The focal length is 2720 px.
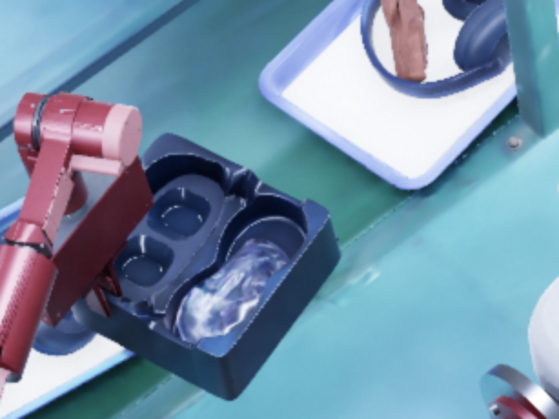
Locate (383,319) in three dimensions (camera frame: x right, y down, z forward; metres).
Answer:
(0.114, 0.121, 2.984)

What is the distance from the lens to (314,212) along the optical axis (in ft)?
8.728

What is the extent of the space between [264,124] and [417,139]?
0.183 meters

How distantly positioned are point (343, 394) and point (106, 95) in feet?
1.669

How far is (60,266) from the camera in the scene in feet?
8.259

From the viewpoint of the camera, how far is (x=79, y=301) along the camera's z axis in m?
2.686

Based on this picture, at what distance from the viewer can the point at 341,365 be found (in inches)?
116.59

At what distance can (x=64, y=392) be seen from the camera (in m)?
2.962

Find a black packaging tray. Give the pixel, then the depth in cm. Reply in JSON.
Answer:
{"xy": [281, 212], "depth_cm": 271.6}

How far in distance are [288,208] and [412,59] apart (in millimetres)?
465

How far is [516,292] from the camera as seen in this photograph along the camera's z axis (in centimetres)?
297.5

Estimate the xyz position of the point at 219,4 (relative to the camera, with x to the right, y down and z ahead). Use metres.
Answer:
(-0.072, -0.245, 3.259)

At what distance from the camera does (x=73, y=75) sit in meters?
3.240

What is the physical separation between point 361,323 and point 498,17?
1.268 feet

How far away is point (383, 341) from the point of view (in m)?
2.969
